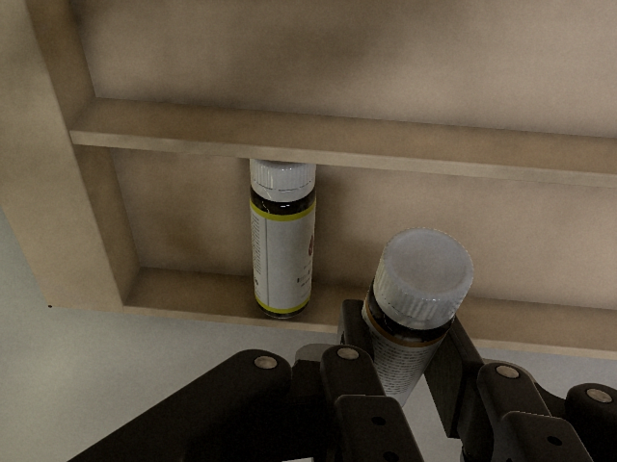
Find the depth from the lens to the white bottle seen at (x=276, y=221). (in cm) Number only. 18.4
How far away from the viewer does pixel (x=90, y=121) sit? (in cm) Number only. 17.2
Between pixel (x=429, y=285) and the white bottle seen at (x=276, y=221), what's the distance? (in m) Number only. 0.073
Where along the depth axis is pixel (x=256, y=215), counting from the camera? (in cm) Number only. 18.7
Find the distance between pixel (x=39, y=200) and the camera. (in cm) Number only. 18.8
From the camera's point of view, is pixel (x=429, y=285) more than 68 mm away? yes
